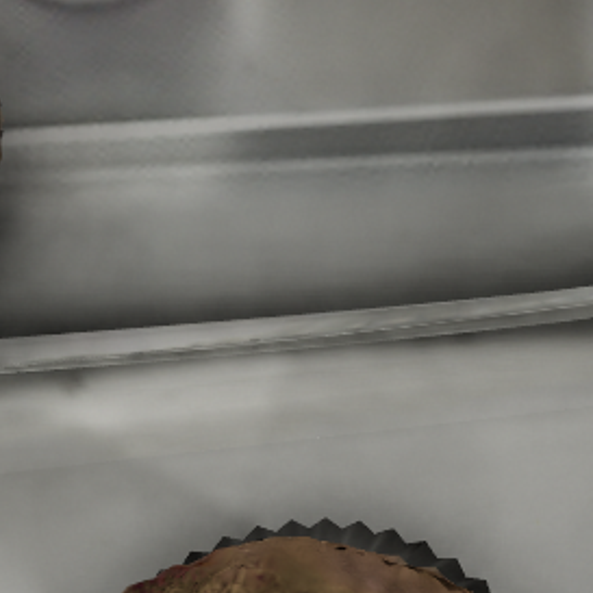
> Where along the depth axis is point (9,213), counting from the camera? Report lengths in inches. Answer in JSON.
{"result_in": 7.6}
> Find out if point (263,150) is farther than 4 inches from the camera
Answer in JSON.
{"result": true}
> Guess how far point (392,174) is from the lens. Report lengths in inches. Answer in JSON.
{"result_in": 7.7}
